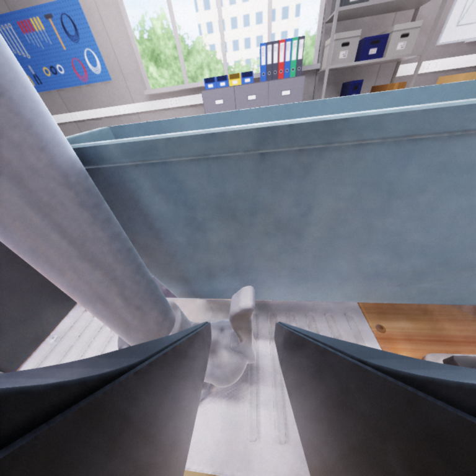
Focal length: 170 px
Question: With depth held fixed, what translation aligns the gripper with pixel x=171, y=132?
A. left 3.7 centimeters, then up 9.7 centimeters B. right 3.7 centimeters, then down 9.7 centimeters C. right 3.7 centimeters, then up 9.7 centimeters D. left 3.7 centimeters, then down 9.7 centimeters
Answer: A

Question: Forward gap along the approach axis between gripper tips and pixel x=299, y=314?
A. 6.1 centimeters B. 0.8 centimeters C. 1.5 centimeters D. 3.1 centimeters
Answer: A

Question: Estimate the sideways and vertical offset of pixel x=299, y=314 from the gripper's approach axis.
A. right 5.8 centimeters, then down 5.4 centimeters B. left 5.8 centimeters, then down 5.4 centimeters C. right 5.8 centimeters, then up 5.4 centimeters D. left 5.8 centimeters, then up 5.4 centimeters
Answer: A

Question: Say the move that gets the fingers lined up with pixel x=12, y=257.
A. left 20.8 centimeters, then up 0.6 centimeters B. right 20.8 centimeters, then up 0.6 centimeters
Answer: A

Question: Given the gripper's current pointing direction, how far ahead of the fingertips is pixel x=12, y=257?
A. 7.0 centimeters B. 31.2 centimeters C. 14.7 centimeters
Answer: A

